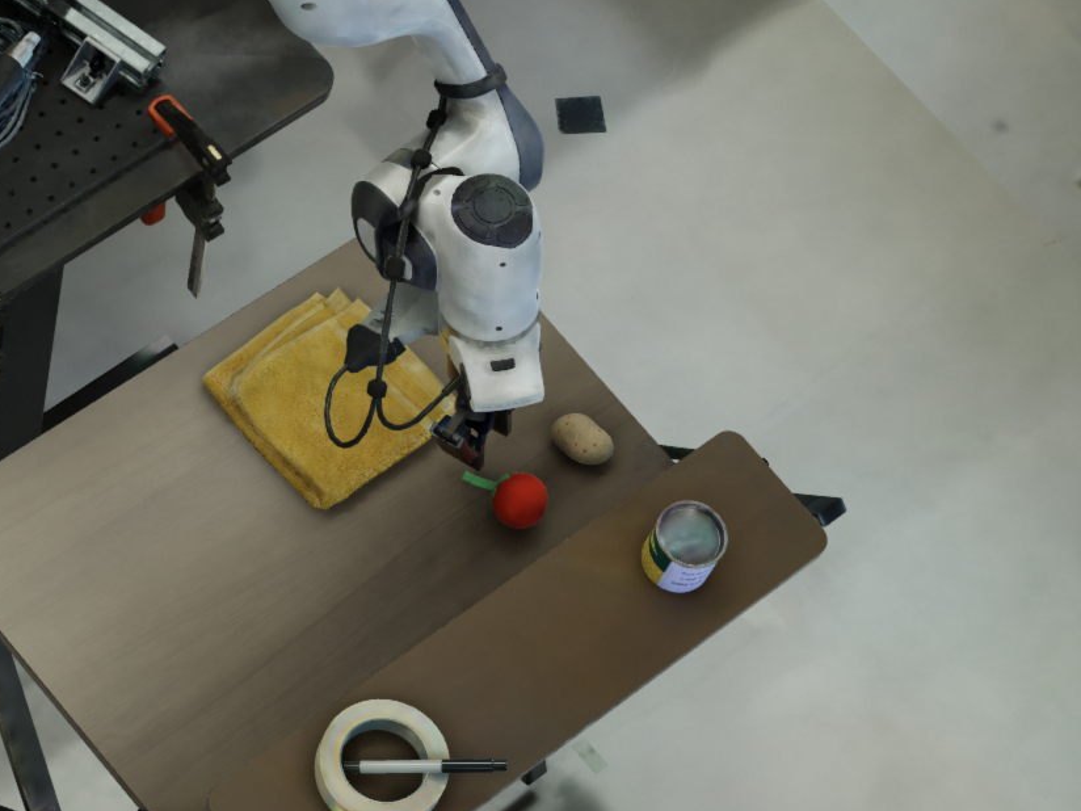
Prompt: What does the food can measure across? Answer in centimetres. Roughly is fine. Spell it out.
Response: six centimetres

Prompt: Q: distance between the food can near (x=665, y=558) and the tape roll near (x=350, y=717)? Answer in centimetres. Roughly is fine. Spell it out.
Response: thirty-two centimetres

